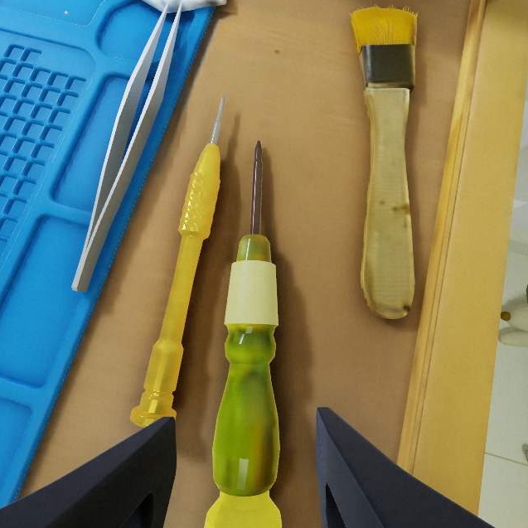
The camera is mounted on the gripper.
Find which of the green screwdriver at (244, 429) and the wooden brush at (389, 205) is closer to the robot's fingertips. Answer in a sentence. The green screwdriver is the nearer one.
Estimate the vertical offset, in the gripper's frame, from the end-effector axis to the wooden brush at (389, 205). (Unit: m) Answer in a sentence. The up/down move of the end effector in its own frame that lines it up with the wooden brush at (389, 205) is 0.052 meters up.
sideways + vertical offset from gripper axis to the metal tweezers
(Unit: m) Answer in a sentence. Move the gripper 0.047 meters left and 0.061 meters up.
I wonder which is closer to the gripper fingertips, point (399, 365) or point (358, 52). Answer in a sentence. That would be point (399, 365).
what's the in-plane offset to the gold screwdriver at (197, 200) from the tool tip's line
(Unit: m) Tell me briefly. 0.019 meters left and 0.054 meters up.
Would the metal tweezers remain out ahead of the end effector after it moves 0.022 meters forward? Yes
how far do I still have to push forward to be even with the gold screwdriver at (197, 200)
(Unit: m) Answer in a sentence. The gold screwdriver at (197, 200) is 0.041 meters ahead.
